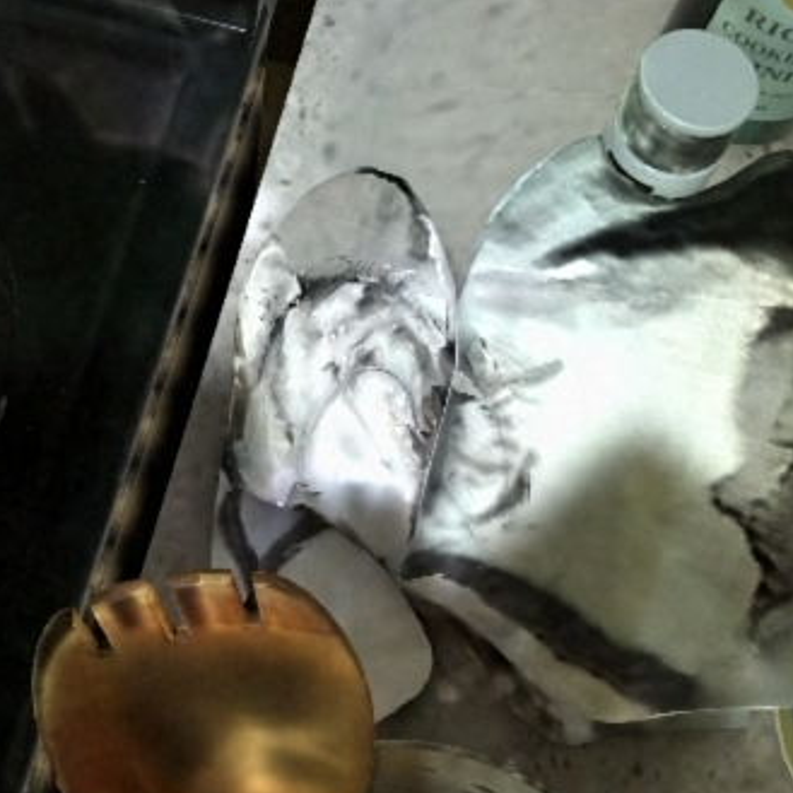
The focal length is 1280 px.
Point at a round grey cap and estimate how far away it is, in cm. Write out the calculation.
Pixel: (692, 66)
Edge pixels: (636, 83), (758, 83)
Apparent span = 758 − 636 = 122 px
Physical span ≈ 4.3 cm
Distance = focal length × physical span ÷ apparent span = 1280 × 4.3 ÷ 122 = 45.1 cm
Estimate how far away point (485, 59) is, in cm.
56.4
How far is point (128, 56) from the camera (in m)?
0.494
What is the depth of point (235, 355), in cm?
48.4
